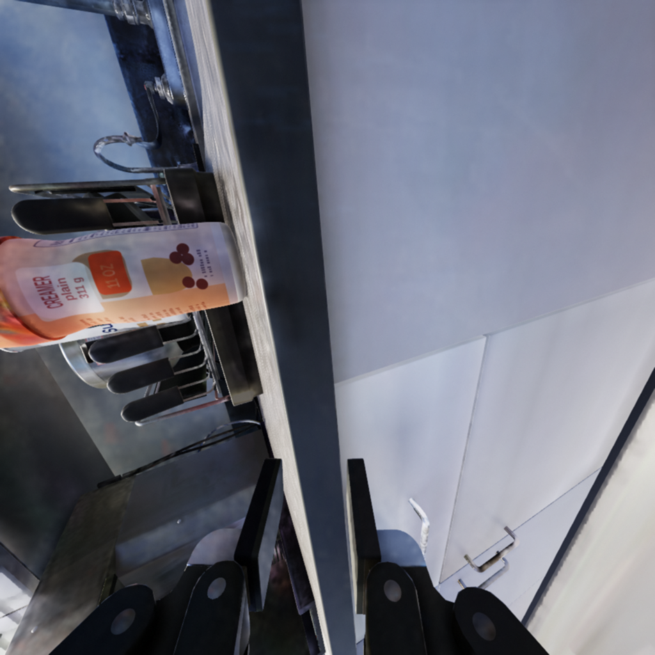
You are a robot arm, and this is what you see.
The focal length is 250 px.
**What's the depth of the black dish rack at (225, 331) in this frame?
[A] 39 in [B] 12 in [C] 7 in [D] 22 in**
B

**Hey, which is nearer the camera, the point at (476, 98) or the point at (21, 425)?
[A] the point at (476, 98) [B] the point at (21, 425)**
A

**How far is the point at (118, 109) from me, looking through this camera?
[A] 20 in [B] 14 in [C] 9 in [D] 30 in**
A

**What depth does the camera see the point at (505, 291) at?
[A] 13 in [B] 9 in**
B

